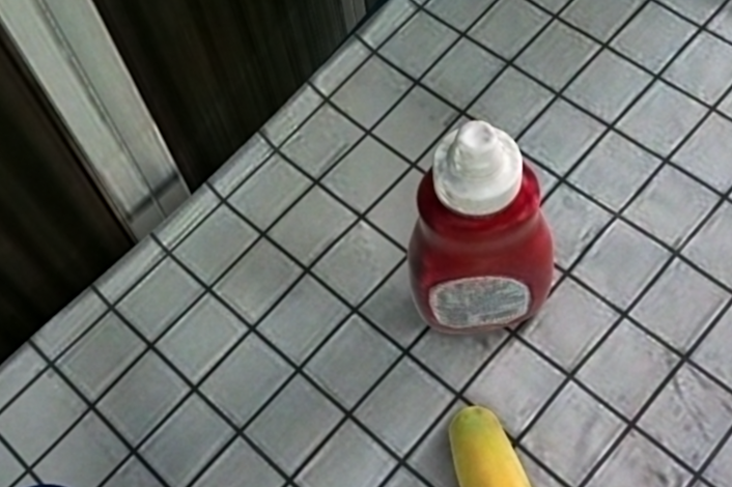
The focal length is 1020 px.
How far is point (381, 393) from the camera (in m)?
0.56
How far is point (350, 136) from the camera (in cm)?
64.6
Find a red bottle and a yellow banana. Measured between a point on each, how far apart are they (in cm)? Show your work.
Red bottle: at (485, 270), depth ≈ 49.2 cm
Yellow banana: at (491, 475), depth ≈ 49.4 cm
Gap across the image ≈ 10.0 cm
Depth gap = 49.4 − 49.2 = 0.2 cm
Distance = √(gap across the image² + depth gap²) = √(10.0² + 0.2²) = 10.0 cm
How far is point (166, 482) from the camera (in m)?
0.55
